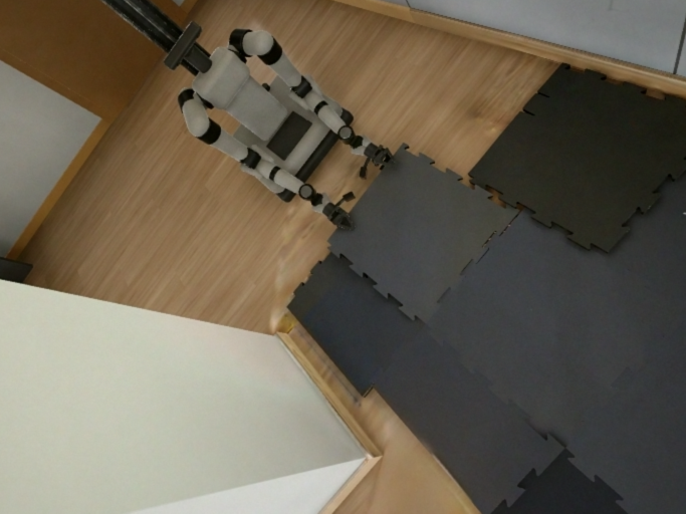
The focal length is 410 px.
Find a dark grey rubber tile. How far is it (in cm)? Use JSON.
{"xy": [522, 286], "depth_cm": 125.4}
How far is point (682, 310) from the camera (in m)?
1.036
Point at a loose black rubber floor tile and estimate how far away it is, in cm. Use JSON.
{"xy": [574, 120], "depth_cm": 131.3}
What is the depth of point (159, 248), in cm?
237.7
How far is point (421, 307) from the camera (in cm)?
139.6
